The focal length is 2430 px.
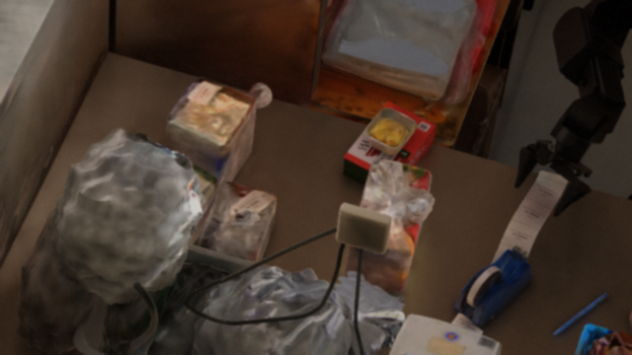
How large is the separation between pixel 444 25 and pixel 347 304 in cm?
83.1

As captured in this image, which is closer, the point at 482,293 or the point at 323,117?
the point at 482,293

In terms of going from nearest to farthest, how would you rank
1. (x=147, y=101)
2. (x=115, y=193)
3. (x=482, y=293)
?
(x=115, y=193)
(x=482, y=293)
(x=147, y=101)

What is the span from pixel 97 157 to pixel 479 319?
0.76 metres

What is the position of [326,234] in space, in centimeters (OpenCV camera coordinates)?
(1.6, 8.7, 372.8)

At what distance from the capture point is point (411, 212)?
436.0 centimetres

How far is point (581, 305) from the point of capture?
4.44 metres

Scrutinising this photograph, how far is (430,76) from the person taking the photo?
4746 millimetres

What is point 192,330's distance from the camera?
4.22 meters

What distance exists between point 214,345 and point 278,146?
2.030 feet

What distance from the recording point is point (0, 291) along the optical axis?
4.36 meters

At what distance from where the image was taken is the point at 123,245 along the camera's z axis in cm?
404.8

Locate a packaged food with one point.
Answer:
(237,235)

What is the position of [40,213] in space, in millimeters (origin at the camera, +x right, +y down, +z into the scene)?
(-506, 66, 4474)

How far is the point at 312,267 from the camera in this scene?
4.44 m

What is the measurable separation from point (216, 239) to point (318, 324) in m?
0.34

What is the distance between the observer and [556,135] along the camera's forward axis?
4361 mm

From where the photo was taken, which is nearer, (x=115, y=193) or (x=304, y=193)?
(x=115, y=193)
